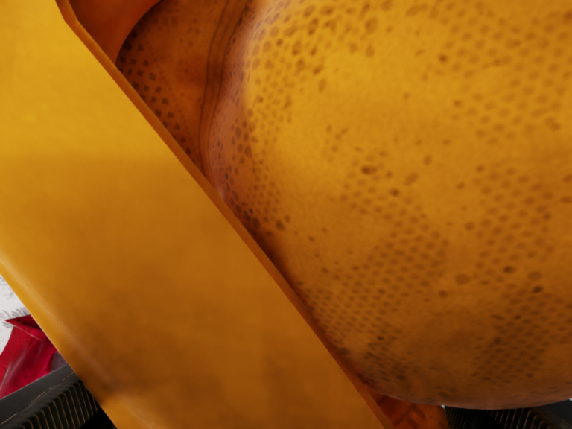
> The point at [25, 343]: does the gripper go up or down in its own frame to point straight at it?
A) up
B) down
B
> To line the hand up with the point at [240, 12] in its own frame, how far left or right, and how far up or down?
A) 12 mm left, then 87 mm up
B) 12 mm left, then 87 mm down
A
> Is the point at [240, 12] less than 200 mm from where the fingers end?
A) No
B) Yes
B
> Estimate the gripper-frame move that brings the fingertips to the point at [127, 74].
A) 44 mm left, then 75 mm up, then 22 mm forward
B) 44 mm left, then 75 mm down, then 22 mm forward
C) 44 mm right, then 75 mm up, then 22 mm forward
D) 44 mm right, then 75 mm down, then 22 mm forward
A
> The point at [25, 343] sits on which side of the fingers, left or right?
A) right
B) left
B
